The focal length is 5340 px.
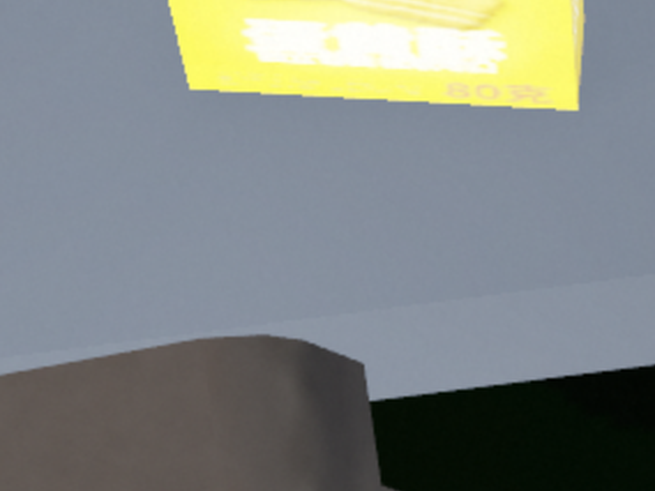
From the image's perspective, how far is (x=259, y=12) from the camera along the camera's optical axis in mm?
1045

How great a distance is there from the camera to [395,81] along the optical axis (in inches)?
42.23

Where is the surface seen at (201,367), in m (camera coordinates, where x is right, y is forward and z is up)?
(-0.015, 0.627, -0.014)

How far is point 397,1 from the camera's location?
3.391 feet

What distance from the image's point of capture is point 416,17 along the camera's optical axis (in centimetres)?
104.0

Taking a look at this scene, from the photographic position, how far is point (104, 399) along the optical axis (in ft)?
2.059

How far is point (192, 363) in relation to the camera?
62.7 centimetres

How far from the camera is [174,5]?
104.5cm

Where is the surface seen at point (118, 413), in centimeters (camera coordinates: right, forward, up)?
(-2.5, 62.7, -2.0)

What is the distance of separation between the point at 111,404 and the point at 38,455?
0.011 m

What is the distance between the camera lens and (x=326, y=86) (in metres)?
1.078

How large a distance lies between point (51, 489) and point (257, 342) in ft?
0.098

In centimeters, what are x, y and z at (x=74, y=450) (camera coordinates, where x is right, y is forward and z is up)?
(-3.0, 62.6, -2.4)

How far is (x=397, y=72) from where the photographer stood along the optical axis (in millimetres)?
1068
